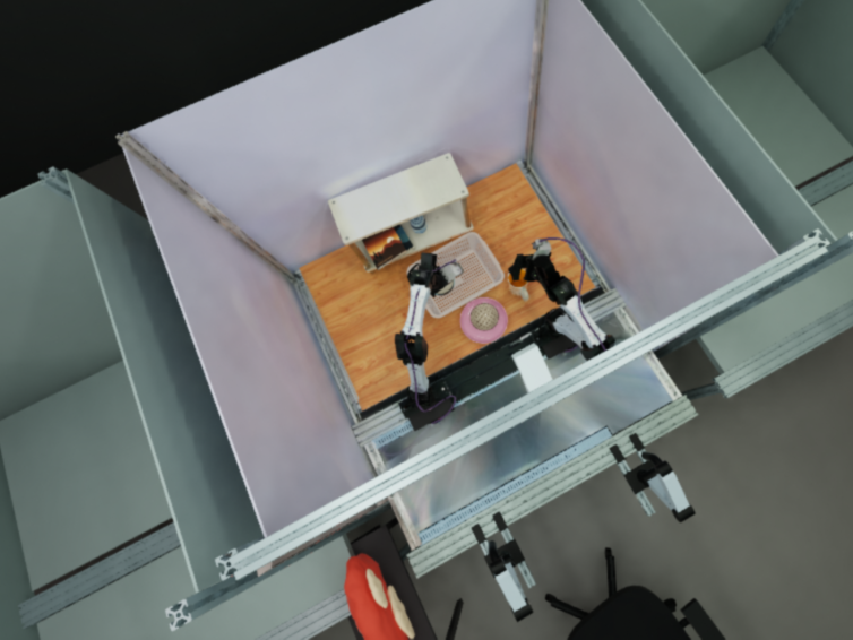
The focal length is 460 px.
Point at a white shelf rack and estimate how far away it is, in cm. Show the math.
Location: (368, 217)
Endpoints: (342, 239), (467, 190)
Apparent size = √((467 − 342)² + (239 − 190)²) = 134 px
Actual size ≈ 50.1 cm
Distance = focal length × actual size ÷ apparent size = 460 × 50.1 ÷ 134 = 172.0 cm
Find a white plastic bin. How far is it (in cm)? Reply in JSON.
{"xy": [470, 236], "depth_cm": 197.5}
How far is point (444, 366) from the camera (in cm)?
192.2
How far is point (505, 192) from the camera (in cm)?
212.9
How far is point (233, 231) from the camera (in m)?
1.621
